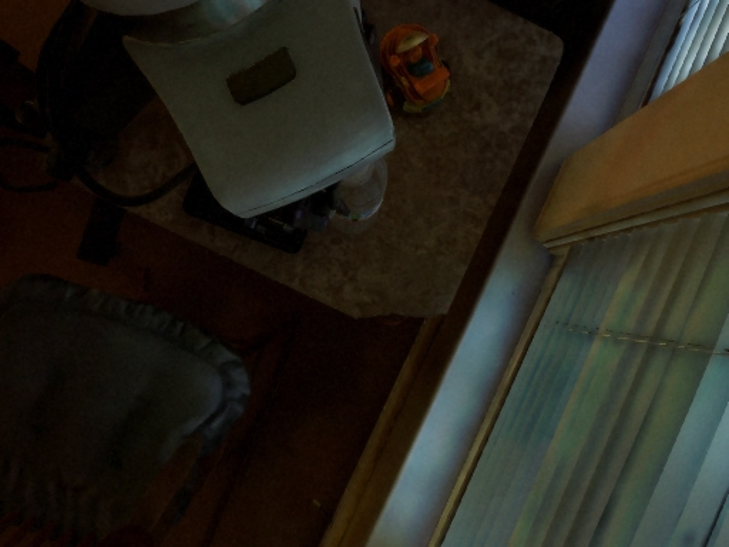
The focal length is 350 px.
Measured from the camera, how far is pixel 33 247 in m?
1.073

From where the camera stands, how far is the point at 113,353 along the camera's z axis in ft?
2.004

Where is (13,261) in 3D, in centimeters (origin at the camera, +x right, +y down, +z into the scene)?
(-107.7, -3.7, 106.9)

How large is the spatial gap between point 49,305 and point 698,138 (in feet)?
3.047

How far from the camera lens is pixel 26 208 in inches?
42.40

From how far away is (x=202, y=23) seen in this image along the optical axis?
0.327 ft

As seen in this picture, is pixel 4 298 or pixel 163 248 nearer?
pixel 4 298

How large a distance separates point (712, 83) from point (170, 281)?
1.210 metres

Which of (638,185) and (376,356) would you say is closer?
(638,185)

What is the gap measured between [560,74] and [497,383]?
0.866 metres

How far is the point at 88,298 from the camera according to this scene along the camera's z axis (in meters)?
0.627

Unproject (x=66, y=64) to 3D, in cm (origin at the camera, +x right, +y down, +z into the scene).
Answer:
(-13.4, -9.4, 15.7)

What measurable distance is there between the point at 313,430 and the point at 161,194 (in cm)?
105.8

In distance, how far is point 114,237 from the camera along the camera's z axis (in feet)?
3.163

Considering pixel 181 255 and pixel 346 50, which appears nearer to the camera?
pixel 346 50

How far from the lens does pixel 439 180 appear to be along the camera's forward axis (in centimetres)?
52.8

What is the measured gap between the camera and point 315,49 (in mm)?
104
